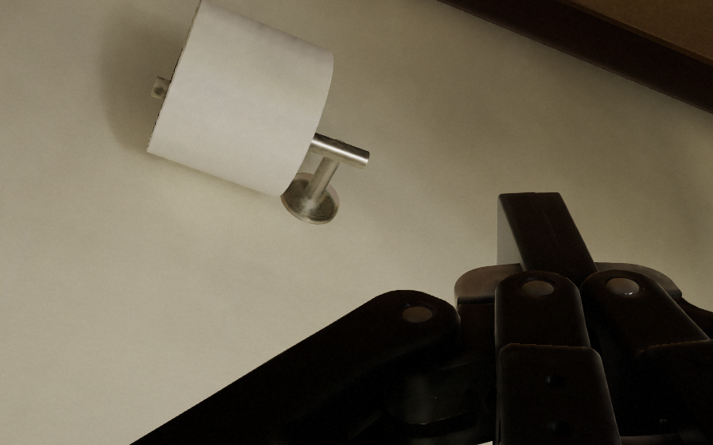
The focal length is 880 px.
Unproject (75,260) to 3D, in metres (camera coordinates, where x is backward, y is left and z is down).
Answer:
(-0.594, 0.189, 0.025)

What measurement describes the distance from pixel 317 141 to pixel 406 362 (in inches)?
21.76

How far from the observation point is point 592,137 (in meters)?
0.967

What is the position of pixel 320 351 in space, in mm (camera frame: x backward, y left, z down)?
(-115, 5, 17)

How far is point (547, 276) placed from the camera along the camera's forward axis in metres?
0.130

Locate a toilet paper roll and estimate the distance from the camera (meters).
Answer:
[235,97], 0.603 meters

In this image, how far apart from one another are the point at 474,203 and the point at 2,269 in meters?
0.417

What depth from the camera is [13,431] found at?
50.3cm

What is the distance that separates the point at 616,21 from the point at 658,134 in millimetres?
204

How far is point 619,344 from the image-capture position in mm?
116

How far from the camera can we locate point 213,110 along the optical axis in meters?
0.602

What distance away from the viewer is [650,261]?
0.862 metres

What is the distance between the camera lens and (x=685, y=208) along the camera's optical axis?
0.950 m

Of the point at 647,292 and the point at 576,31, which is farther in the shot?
the point at 576,31

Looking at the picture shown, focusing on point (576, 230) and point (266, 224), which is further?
point (266, 224)

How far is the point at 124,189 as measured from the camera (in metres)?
0.651

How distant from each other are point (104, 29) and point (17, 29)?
7.3cm

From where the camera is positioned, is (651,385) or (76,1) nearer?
(651,385)
